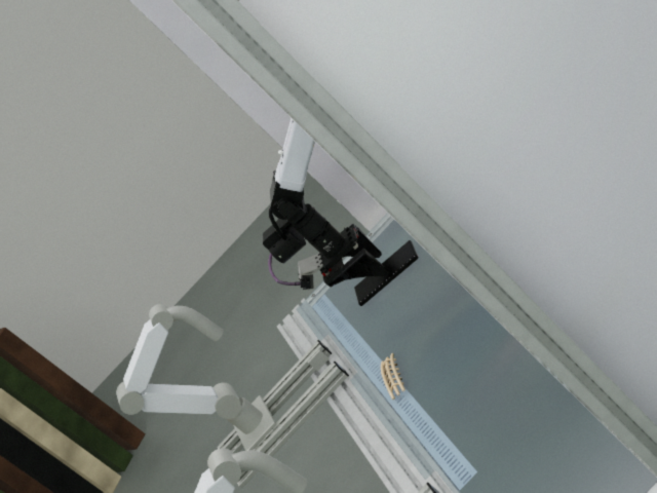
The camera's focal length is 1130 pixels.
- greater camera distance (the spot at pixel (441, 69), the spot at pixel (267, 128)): the spot at pixel (267, 128)
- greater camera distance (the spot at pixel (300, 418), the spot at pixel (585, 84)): the spot at pixel (300, 418)
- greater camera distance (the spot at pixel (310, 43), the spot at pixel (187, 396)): the spot at pixel (187, 396)
